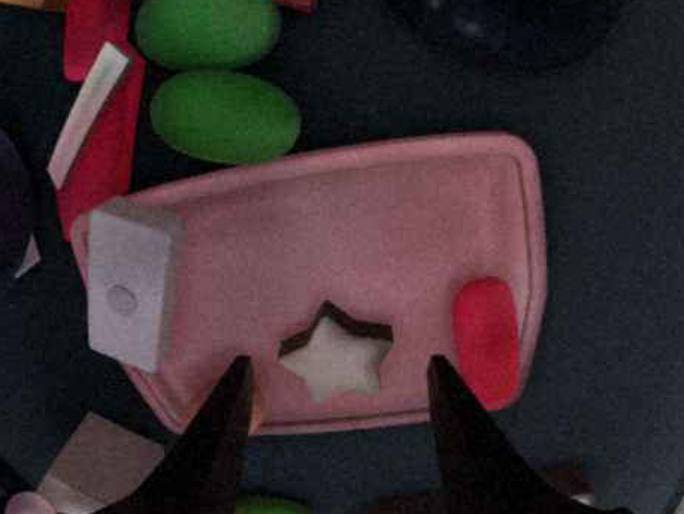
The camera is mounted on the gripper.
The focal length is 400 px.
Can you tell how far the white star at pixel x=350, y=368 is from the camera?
0.180 m
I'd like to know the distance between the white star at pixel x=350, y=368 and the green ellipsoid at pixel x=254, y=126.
0.114 m
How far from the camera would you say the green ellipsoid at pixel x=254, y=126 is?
0.131 m
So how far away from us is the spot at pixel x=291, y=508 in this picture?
0.253 m
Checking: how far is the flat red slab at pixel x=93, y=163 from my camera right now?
0.158 m
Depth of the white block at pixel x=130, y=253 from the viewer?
0.149 m
